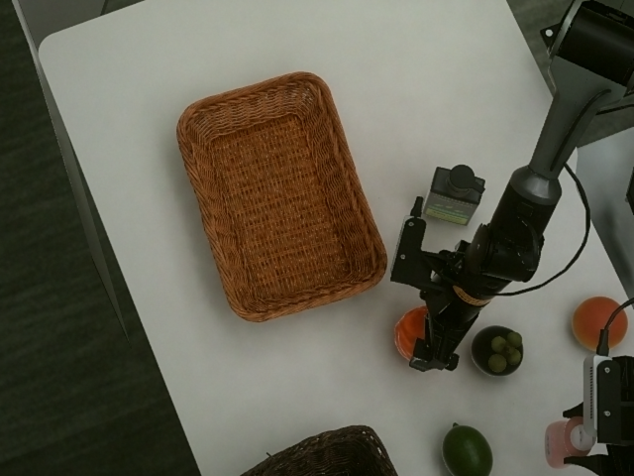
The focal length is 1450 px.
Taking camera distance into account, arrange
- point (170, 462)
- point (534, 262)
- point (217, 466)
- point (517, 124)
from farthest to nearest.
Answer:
point (170, 462) > point (517, 124) > point (217, 466) > point (534, 262)

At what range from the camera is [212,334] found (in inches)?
71.26

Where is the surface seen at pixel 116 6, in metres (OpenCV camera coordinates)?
(-0.378, -0.436, 2.730)

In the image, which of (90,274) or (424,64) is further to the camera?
(90,274)

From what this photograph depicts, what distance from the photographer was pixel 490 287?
1603mm

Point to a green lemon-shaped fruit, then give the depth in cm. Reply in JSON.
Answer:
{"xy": [472, 451], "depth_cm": 172.3}

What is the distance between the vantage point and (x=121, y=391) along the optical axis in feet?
8.329

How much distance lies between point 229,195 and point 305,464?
36.2cm

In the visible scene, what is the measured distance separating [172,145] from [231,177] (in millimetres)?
87

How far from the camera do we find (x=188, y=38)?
1.913 metres

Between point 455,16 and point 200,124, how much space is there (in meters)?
0.378

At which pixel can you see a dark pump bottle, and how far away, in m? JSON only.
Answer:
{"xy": [466, 188], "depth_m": 1.734}

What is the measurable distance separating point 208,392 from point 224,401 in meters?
0.023

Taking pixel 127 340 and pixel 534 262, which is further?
pixel 127 340

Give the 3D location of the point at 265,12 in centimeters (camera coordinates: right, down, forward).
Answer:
(-6.8, -30.0, 192.8)

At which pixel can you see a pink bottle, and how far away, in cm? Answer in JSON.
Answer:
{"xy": [553, 442], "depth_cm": 166.3}

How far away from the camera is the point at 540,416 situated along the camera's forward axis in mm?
1800

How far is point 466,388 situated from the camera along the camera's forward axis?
71.07 inches

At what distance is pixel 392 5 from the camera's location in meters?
1.938

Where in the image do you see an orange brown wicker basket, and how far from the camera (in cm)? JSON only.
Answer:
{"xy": [219, 222], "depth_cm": 180.7}

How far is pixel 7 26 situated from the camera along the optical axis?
271.0 cm

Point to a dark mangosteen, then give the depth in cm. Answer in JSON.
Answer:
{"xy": [499, 351], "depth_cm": 175.6}
